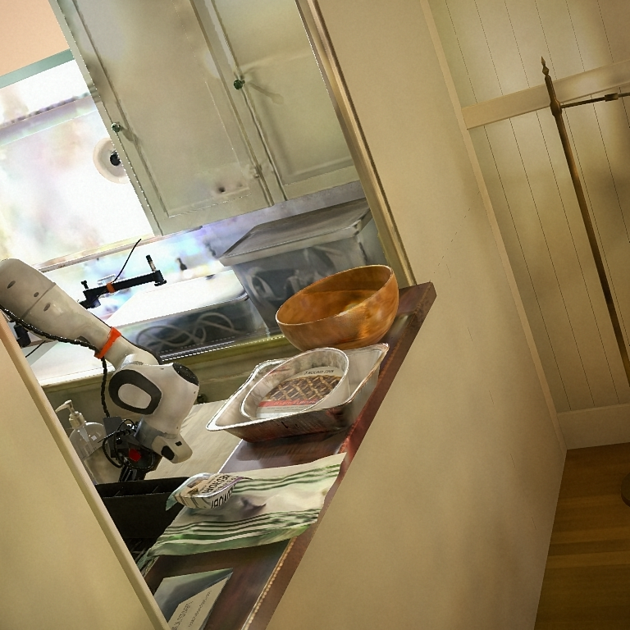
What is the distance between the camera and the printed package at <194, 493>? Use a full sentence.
The z-distance from the camera to the printed package at <194, 493> is 1.54 m.
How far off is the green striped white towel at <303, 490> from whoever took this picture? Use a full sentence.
The green striped white towel at <303, 490> sits 1.53 m from the camera.
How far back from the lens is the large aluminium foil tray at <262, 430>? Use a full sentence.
Measured from the camera, the large aluminium foil tray at <262, 430> is 1.74 m away.
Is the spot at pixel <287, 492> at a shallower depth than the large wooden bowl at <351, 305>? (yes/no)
Yes
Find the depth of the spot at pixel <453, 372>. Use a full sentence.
The distance from the camera to the spot at pixel <453, 372> comes out to 2.38 m.
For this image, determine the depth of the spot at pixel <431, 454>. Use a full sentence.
The range from the camera to the spot at pixel <431, 454> is 2.14 m.
